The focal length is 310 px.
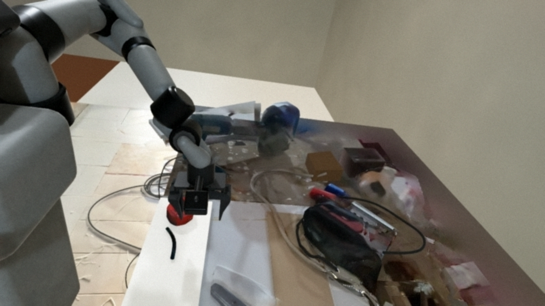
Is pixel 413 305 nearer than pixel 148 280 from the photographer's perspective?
No

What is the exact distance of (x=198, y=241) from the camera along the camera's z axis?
72.7 centimetres

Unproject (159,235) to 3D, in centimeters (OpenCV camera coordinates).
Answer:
(-26.4, 19.3, 72.4)

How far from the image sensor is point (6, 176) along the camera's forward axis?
34.4 centimetres

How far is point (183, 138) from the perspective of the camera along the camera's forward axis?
57.4 centimetres

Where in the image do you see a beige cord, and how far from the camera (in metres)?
(267, 203), 0.889 metres

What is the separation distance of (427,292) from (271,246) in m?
0.360

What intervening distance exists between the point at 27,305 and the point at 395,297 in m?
0.687

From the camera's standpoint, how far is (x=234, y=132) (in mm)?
1091

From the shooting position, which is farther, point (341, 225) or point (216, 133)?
point (216, 133)

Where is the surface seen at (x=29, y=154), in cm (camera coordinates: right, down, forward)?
(-29.8, 0.2, 38.0)

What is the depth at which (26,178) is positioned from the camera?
0.377 meters

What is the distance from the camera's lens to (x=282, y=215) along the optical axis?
0.874 meters

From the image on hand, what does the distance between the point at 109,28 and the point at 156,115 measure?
249mm

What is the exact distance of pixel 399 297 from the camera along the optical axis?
0.696 meters

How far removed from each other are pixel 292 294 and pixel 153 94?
498mm

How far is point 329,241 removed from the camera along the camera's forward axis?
740mm
